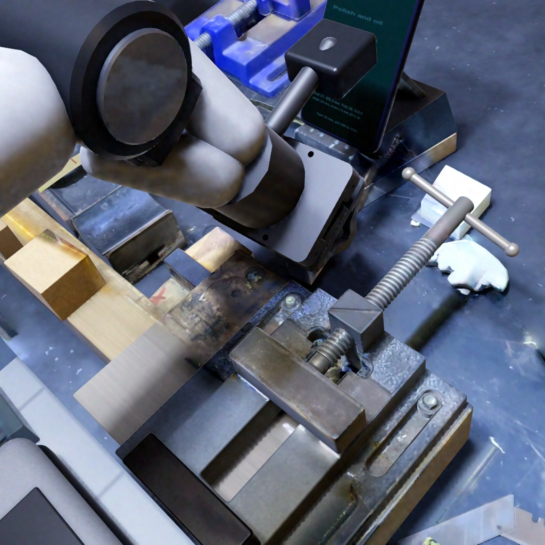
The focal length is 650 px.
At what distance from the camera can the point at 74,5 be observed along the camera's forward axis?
24.1 centimetres

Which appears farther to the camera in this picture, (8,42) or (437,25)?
(437,25)

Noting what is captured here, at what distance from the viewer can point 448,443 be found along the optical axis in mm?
358

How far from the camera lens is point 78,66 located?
0.23 meters

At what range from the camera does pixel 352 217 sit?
0.45 meters

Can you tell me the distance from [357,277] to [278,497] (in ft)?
0.65

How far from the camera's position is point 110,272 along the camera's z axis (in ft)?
1.54

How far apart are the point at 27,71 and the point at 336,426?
211 mm

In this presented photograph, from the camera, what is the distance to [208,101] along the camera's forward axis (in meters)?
0.33

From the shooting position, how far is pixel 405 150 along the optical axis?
505mm

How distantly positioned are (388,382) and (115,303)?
20.2 cm

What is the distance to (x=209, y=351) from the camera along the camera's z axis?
41.4cm

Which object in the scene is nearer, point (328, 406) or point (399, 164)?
point (328, 406)

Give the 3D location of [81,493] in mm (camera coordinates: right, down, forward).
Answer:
(-352, 406, 1198)

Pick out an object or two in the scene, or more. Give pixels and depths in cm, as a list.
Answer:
- long wooden beam [50, 274]: 43.5 cm
- white tissue wad [478, 271]: 45.3 cm

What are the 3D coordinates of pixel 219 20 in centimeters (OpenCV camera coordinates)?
(-5.2, -24.3, 62.8)

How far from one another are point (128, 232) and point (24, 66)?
0.905 ft

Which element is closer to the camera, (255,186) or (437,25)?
(255,186)
